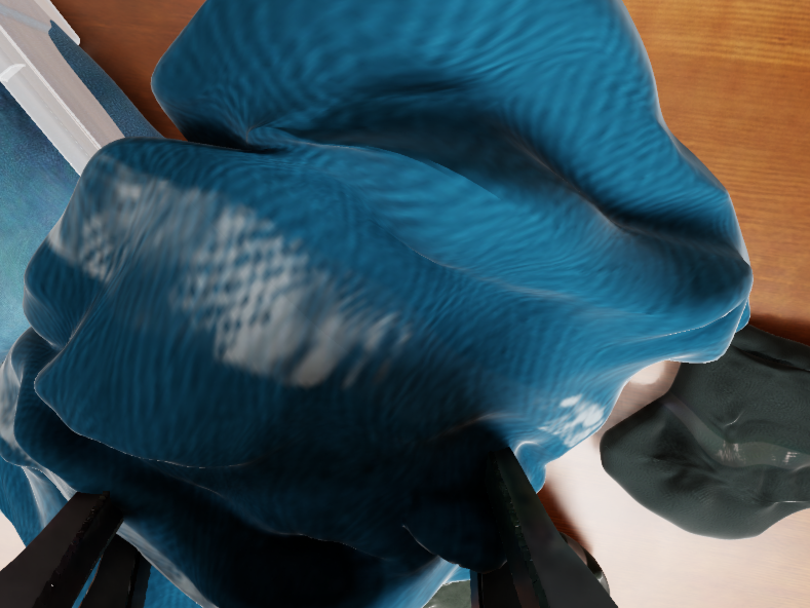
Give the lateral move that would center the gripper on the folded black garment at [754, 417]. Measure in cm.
Around 28.7 cm to the right.
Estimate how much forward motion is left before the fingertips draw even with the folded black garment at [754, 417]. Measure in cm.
Estimated 11.0 cm.
